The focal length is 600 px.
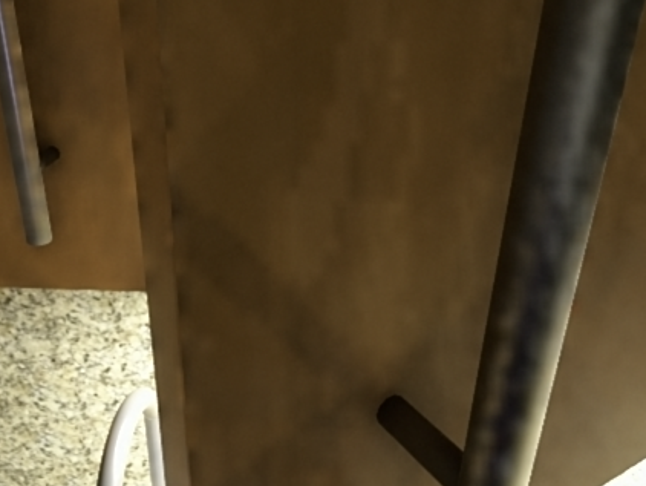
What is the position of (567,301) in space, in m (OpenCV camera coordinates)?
(0.037, 0.009, 0.091)

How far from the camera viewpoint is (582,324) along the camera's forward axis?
172 millimetres

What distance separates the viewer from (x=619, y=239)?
16.5 cm

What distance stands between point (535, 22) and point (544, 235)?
52mm

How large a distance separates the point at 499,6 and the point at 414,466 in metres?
0.108

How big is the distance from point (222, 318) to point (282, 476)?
4.4cm

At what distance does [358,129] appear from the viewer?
103mm

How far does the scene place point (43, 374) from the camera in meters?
0.746

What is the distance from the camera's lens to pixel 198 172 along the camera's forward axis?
9.0cm

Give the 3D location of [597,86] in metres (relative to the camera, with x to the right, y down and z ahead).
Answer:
(0.035, -0.020, 0.077)

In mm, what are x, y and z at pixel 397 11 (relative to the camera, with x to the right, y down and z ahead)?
(12, -38, 99)

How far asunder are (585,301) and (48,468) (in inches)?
32.96

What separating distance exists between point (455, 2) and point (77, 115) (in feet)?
0.809

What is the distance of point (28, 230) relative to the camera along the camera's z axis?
0.945 feet

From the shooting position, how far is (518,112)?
124mm

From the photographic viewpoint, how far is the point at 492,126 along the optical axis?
12.1cm

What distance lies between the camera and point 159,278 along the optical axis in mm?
102

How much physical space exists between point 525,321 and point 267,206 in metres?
0.044
